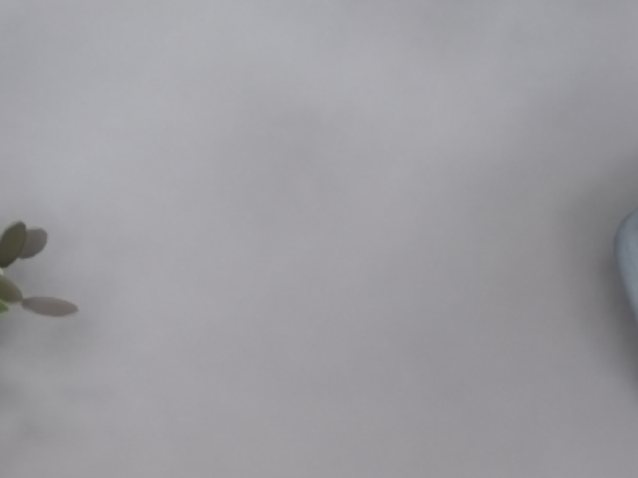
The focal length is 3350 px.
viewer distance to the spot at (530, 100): 90.3cm.
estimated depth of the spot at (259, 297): 87.7cm.
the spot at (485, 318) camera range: 87.1cm.
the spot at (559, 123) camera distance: 89.9cm.
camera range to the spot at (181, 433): 85.9cm.
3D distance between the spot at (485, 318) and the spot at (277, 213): 6.4cm.
